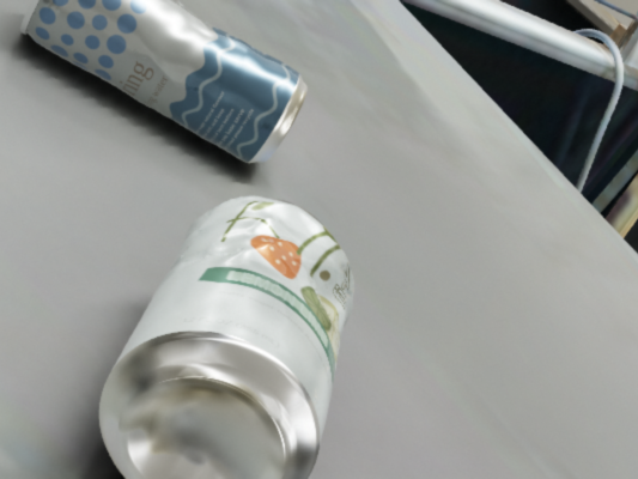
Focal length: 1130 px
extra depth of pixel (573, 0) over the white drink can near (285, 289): 131.2 cm
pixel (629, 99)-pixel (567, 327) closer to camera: pixel (567, 327)
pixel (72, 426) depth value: 35.4 cm
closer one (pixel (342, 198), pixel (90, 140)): pixel (90, 140)
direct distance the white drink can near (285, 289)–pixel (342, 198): 25.9 cm
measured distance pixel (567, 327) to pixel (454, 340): 12.1 cm
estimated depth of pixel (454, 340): 55.2 cm
